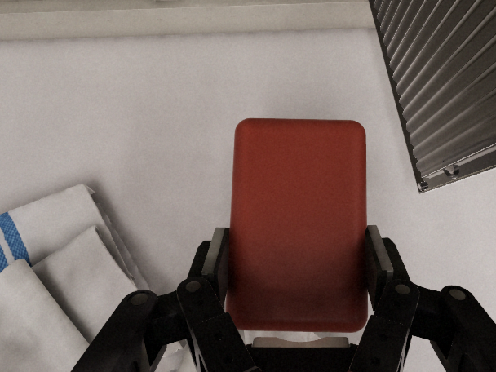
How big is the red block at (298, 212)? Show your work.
Actual size: about 9.7 cm
Endpoints: (296, 332), (300, 119)
Size in pixels = sqrt((300 - 296)^2 + (332 - 119)^2) = 213 px
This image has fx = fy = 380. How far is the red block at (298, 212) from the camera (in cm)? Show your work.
Depth = focal length * actual size / size in pixels = 380 * 9.7 / 213 = 17.3 cm
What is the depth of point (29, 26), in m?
0.373
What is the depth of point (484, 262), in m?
0.369
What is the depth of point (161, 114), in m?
0.387
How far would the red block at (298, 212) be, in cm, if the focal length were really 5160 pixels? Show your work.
Depth = focal length * actual size / size in pixels = 5160 * 9.7 / 213 = 235.0 cm
